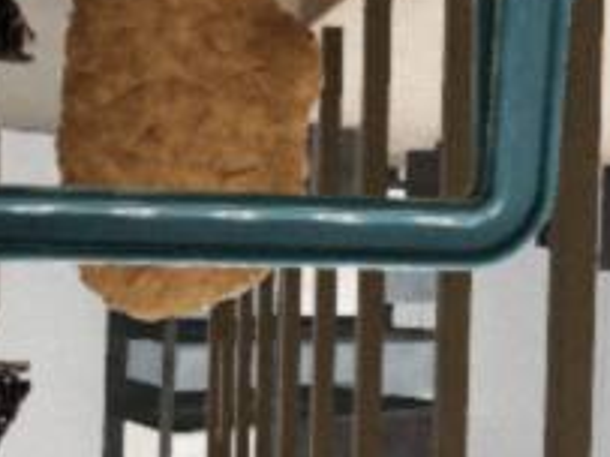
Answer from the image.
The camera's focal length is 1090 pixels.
Looking at this photo, is the surface at (268, 220) farther from the camera than the surface at (596, 13)?
(a) Yes (b) No
(b)

Could you check which is nearer to the camera, the surface at (133, 199) or the surface at (208, 46)?
(a) the surface at (133, 199) (b) the surface at (208, 46)
(a)

Give me the range from the camera to the surface at (208, 269).
(a) 485.4 centimetres (b) 262.1 centimetres (c) 899.1 centimetres (d) 141.5 centimetres
(d)

What distance separates the surface at (133, 199) from the surface at (458, 275)?
(a) 100.4 centimetres (b) 160.6 centimetres
(a)

Distance of the surface at (458, 275) from the lens?
(a) 235.1 centimetres (b) 115.8 centimetres
(b)

distance from the surface at (208, 269) to the surface at (268, 220)?
(a) 124.3 centimetres (b) 212.5 centimetres
(a)

How far would I have to move to get from the surface at (596, 13) to the surface at (208, 46) in a straight line?
(a) 21.2 centimetres (b) 66.6 centimetres (c) 37.6 centimetres
(b)

What distance is the surface at (461, 347) from the camera at?
(a) 246.5 centimetres (b) 115.9 centimetres
(b)

